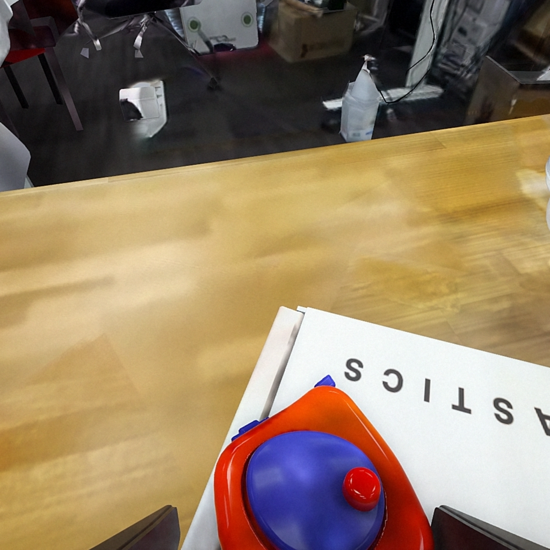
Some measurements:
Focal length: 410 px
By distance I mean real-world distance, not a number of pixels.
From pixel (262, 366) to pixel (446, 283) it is twenty-three centimetres.
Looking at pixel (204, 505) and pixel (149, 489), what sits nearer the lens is pixel (204, 505).
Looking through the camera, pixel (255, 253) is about thirty-five centimetres away.
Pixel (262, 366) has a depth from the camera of sixteen centimetres.
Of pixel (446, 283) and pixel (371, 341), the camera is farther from pixel (446, 283).
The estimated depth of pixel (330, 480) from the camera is ten centimetres.
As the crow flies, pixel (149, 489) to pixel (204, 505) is thirteen centimetres.
